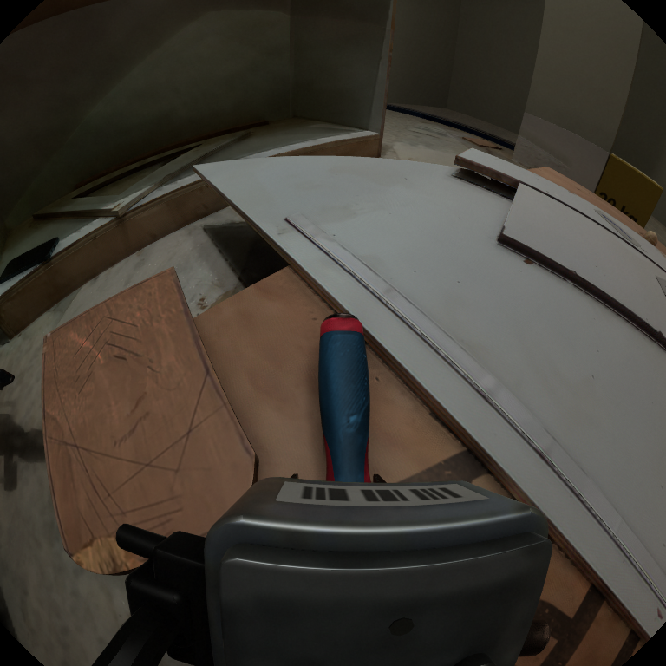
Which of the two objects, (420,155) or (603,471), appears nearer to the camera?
(603,471)

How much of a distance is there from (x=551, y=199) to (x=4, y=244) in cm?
129.0

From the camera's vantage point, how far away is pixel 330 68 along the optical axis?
832 mm

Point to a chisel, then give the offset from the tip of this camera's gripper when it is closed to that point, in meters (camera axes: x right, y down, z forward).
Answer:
[351,421], offset (0.009, -0.035, 0.005)

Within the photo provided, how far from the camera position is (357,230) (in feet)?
1.101

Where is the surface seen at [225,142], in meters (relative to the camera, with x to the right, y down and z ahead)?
(-0.325, -0.573, 0.750)

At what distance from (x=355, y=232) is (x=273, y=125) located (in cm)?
99.3

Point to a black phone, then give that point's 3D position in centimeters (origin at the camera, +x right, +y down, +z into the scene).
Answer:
(33, 259), at (-59.6, -14.6, 38.1)

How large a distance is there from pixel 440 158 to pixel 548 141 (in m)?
0.694

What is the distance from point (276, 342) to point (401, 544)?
22.8cm

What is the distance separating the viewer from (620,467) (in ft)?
0.502

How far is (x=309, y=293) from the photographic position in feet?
0.935

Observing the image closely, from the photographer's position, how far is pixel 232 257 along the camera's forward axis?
53.9cm

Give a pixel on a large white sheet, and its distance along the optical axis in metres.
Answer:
(581,342), 0.239 metres

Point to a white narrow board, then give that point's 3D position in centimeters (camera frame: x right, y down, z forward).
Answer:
(490, 165), at (29.4, -31.4, 45.5)

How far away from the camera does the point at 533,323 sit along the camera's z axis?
0.828 ft

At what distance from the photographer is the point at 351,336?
0.209m

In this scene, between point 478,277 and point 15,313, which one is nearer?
point 478,277

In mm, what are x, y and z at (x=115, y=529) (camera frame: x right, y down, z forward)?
(-137, 123, 128)

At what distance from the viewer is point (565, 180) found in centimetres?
67.7
